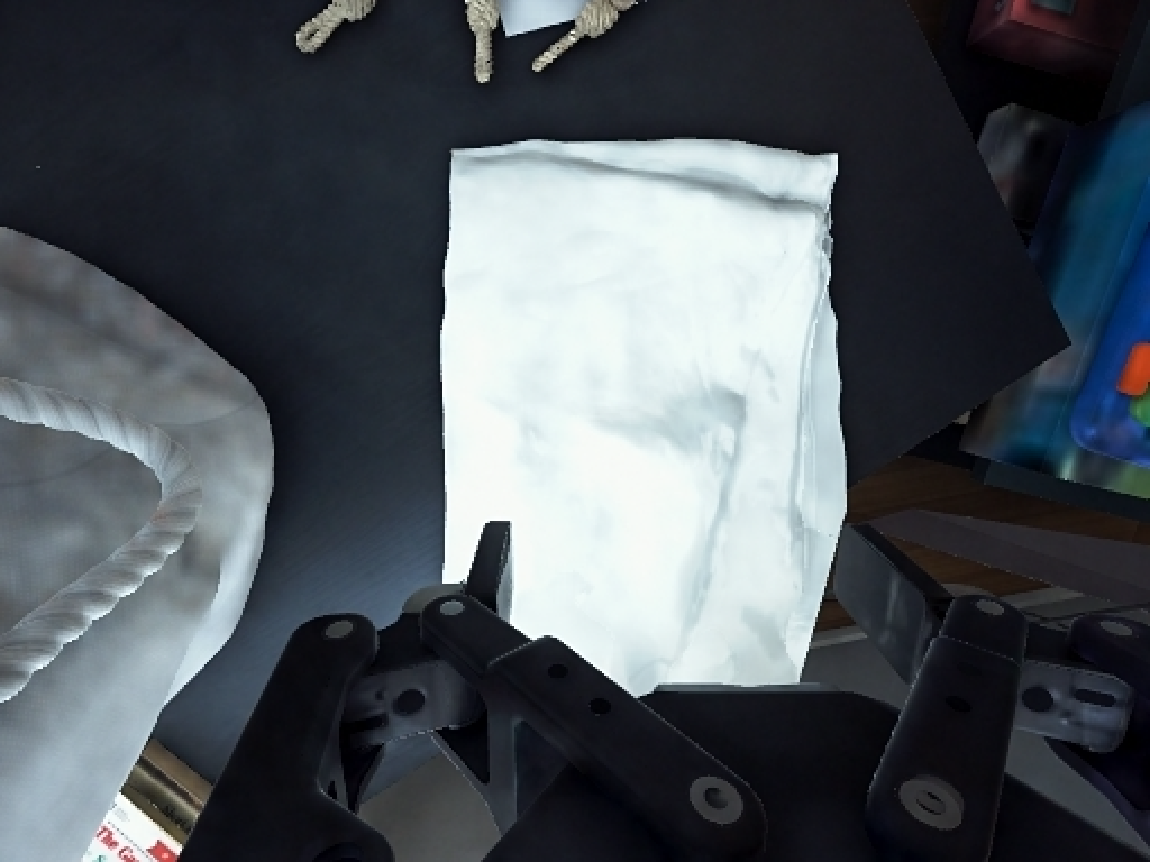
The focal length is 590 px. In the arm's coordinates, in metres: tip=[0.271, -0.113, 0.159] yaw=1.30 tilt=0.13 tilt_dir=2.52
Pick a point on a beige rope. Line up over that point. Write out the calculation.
Beige rope: at (340, 5)
Where the gripper would land: (591, 419)
Gap right in the image: about -0.151 m
Gap up in the image: about 0.239 m
Image right, in the arm's axes = (cos(yaw), sin(yaw)) = (cos(1.30), sin(1.30)) = (0.267, 0.964)
Image up, in the arm's axes = (-sin(yaw), cos(yaw)) = (-0.964, 0.267)
Move = gap right * image right + gap up * image up = -0.151 * (0.267, 0.964) + 0.239 * (-0.964, 0.267) = (-0.271, -0.082) m
Target = tip + move = (0.271, -0.113) + (-0.271, -0.082) = (0.000, -0.195) m
Distance to move = sqrt((-0.271)^2 + (-0.082)^2) = 0.283 m
Lined up to begin with (within 0.02 m)? 0.283 >= 0.02, so no
